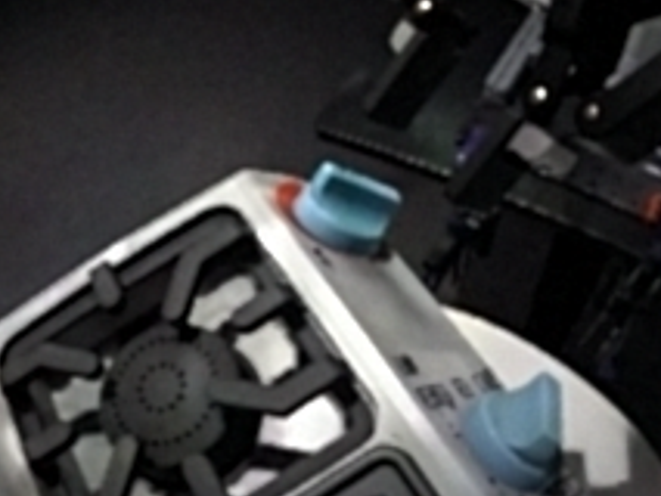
point (x=581, y=249) range from camera: 786 millimetres
point (x=41, y=398) range from camera: 235 millimetres
point (x=377, y=305) range from camera: 229 millimetres
